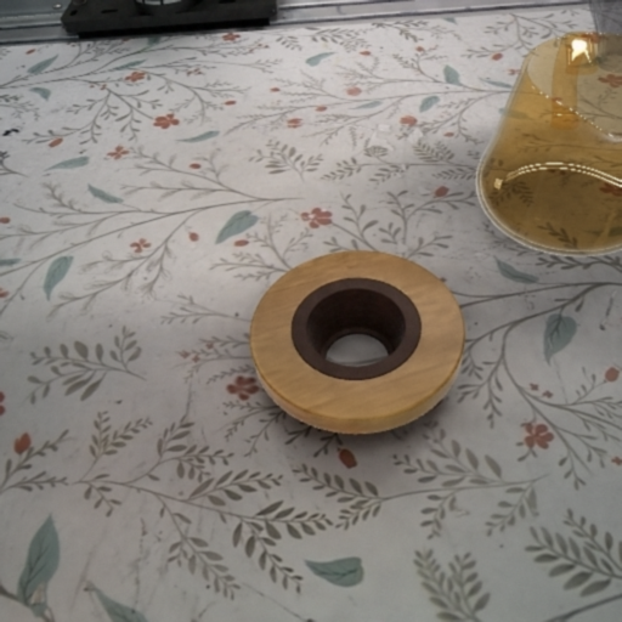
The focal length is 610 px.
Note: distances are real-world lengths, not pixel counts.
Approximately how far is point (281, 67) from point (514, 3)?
219 mm

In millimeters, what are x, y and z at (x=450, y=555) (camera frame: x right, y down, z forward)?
(55, 97, 242)

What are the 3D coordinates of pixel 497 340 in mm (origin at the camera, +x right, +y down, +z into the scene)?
(94, 15, 306)

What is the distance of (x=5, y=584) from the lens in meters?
0.250

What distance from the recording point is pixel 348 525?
253mm

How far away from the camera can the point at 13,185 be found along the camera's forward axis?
1.389 feet

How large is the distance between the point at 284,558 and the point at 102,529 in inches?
3.16

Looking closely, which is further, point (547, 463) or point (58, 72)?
point (58, 72)

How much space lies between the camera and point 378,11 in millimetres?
547

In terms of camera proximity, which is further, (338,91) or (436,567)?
(338,91)

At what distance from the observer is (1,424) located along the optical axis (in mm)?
299

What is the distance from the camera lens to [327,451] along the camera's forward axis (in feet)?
0.904

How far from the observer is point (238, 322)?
32.8cm

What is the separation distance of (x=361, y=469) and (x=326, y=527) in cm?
3.0

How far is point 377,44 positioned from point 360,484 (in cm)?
38.3

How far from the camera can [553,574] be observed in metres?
0.234

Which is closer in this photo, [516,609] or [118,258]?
[516,609]

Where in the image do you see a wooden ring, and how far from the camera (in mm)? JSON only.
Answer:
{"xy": [346, 298], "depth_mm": 303}
